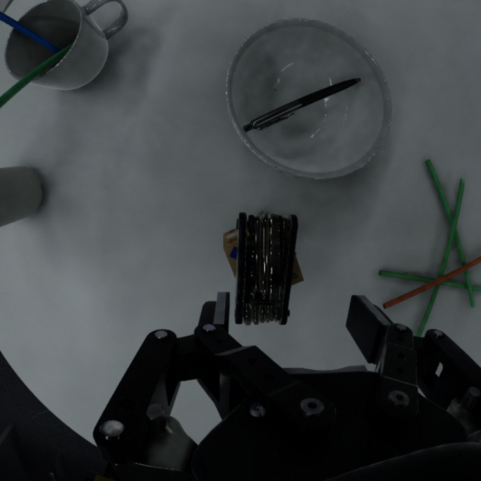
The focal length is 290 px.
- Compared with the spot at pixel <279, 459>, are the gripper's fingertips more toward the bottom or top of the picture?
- top
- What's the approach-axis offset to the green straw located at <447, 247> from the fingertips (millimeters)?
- 167 millimeters
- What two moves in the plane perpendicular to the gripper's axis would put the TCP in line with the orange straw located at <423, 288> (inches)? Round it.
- right: 9 inches / down: 2 inches
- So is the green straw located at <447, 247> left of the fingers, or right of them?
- right
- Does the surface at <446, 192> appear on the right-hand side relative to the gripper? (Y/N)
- Y
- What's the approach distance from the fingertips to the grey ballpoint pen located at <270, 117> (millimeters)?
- 108 millimeters
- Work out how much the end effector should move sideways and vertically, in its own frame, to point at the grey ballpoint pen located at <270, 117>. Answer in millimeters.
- left: 1 millimeter, up: 124 millimeters
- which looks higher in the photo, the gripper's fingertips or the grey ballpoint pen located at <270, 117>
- the grey ballpoint pen located at <270, 117>
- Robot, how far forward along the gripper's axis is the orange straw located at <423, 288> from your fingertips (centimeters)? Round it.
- 16 centimeters
